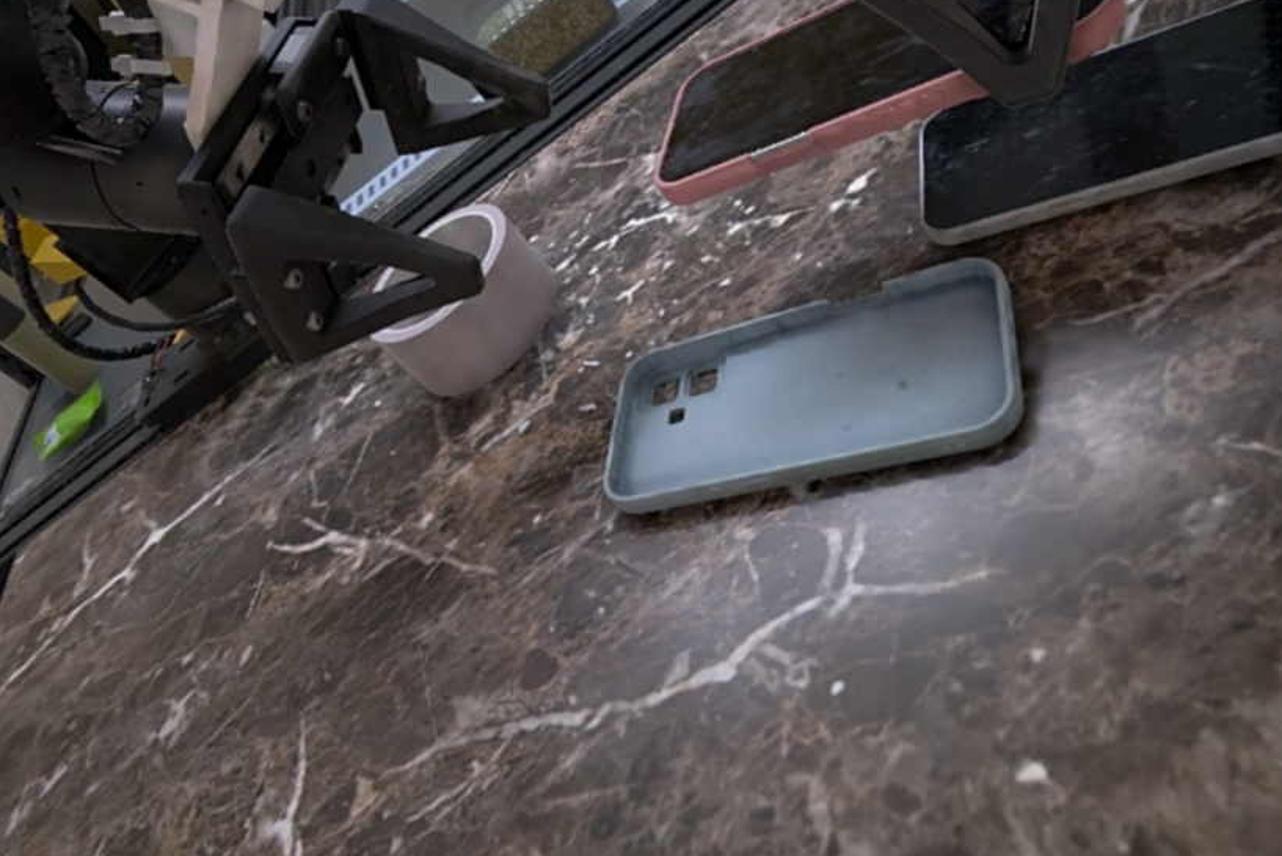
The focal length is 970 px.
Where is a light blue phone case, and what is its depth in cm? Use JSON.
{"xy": [903, 388], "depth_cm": 32.9}
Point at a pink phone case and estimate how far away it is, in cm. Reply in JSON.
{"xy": [706, 186], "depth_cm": 33.2}
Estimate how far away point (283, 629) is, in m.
0.46
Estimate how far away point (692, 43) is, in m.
0.57
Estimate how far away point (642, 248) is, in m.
0.47
